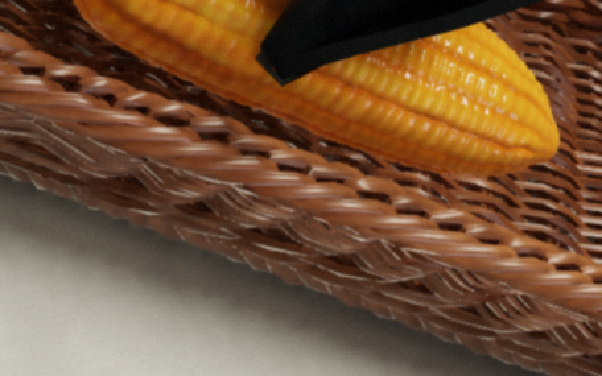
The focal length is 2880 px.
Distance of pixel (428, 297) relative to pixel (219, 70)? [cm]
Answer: About 9.5 cm, straight-line.
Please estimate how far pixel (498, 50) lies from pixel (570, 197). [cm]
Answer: It's about 10.6 cm.
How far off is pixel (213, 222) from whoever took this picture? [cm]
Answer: Its depth is about 72.2 cm.
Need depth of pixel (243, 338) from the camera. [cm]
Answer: Roughly 72.6 cm from the viewpoint.
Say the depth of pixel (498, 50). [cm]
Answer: Around 70.9 cm.
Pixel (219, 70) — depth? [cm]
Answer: It's about 68.8 cm away.
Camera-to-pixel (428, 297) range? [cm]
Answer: The camera is 74.3 cm from pixel (428, 297).
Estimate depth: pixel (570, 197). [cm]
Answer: It's 80.5 cm away.
